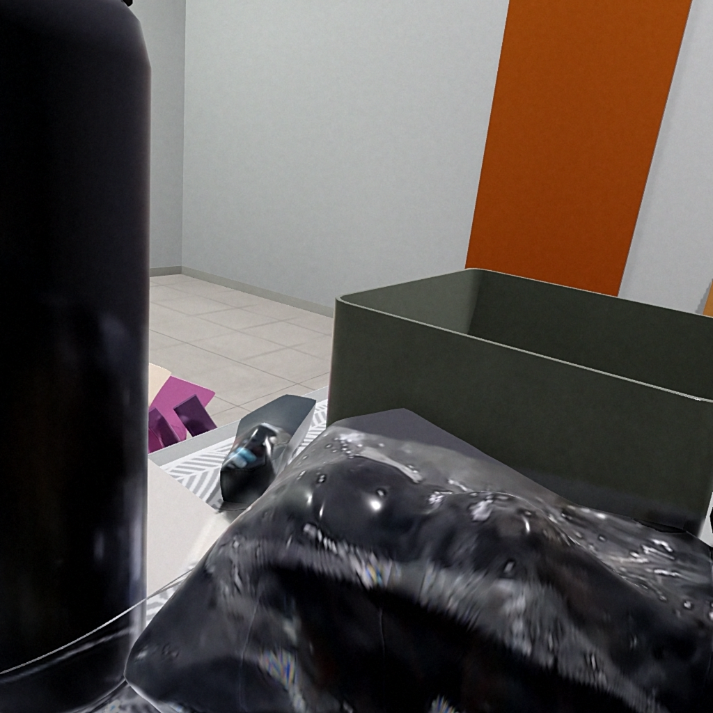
The point at column 245, row 427 sits deeper in the scene than the point at column 10, row 412, by 22 centimetres.
The z-distance from the camera to the point at column 465, row 289 is 48 centimetres.
A straight line from the point at column 44, row 10 to the point at column 10, row 412 would be 11 centimetres long.
Of the point at column 580, row 349 and the point at column 153, row 576, the camera is closer to the point at column 153, row 576.
Measured point to point, the point at column 400, row 505 and the point at column 153, row 576 are 16 centimetres apart.
From the viewpoint of this photo, the point at column 44, row 10 is 14 centimetres away.
Looking through the camera, the point at column 400, row 505 is about 20 centimetres away.
